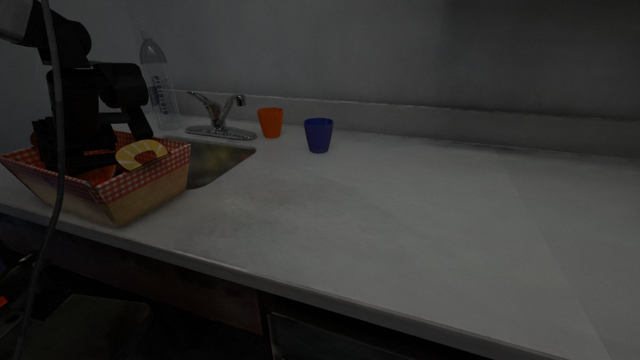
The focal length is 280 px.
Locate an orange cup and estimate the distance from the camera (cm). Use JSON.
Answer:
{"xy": [271, 127], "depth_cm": 82.7}

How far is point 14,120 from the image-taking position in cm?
98.9

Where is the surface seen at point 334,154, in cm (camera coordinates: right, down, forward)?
(3.9, -6.8, 73.7)

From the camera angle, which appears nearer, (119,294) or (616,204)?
(616,204)

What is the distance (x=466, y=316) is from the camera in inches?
12.30

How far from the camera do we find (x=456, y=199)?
53.2cm

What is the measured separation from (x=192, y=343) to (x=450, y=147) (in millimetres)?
1226

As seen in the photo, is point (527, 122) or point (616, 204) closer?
point (616, 204)

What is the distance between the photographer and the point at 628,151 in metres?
0.69

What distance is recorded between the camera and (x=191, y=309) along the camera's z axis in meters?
0.50

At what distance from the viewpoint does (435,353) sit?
33.9 centimetres

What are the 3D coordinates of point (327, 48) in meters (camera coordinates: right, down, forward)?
(0.023, -0.390, 0.831)

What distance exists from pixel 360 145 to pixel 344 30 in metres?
0.33

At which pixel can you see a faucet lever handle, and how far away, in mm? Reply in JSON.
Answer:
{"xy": [211, 107], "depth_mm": 816}

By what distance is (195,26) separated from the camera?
0.94 meters

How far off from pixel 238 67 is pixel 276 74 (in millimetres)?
143

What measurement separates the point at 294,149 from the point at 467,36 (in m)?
0.53

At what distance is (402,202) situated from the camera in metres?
0.52

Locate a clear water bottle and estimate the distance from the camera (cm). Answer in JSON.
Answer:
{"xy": [167, 99], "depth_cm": 88.6}

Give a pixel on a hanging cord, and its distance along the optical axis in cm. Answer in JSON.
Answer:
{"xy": [56, 213], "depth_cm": 21.6}

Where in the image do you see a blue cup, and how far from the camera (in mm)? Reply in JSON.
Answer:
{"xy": [315, 137], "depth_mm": 711}

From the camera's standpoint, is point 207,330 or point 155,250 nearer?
point 155,250

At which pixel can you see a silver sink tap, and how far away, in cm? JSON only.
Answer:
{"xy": [242, 103], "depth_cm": 68.9}
